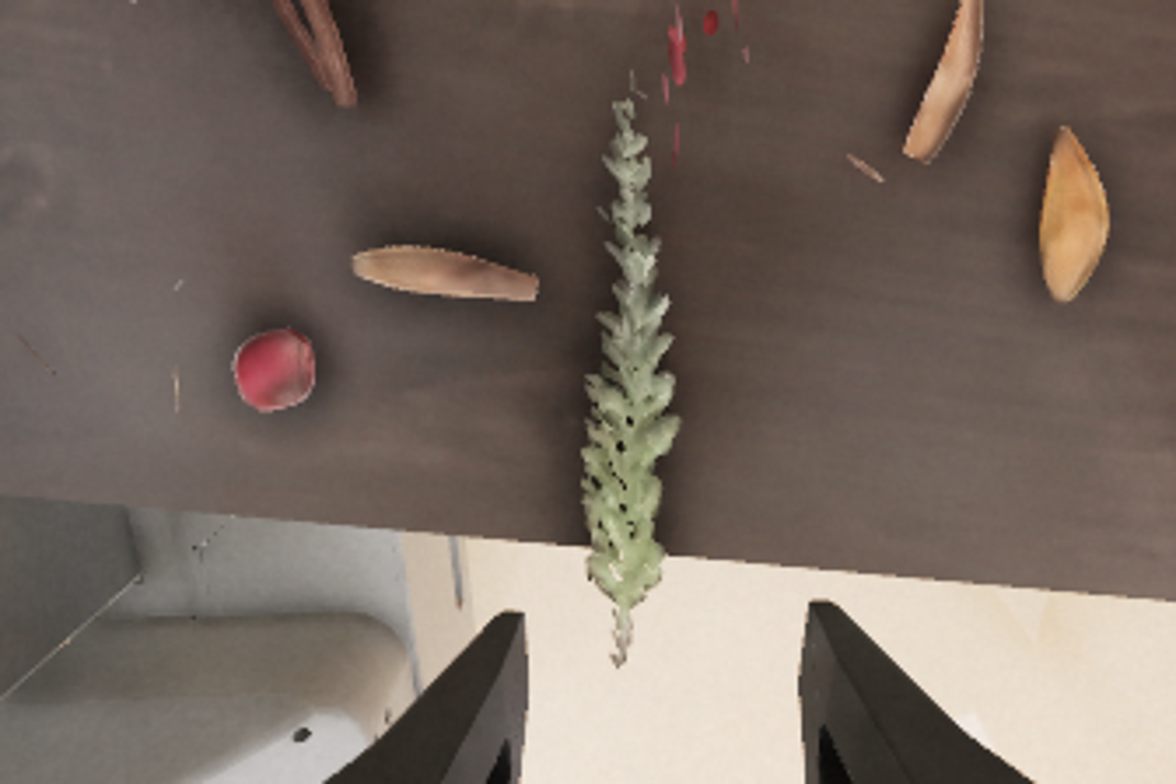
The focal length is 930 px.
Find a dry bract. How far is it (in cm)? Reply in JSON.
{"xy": [397, 267], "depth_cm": 14.7}
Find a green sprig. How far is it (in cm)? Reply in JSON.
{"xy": [649, 495], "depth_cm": 16.2}
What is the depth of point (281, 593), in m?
0.684
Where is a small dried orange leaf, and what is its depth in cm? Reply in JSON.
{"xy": [1083, 229], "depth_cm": 15.1}
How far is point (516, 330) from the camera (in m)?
0.156
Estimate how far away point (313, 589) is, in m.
0.684
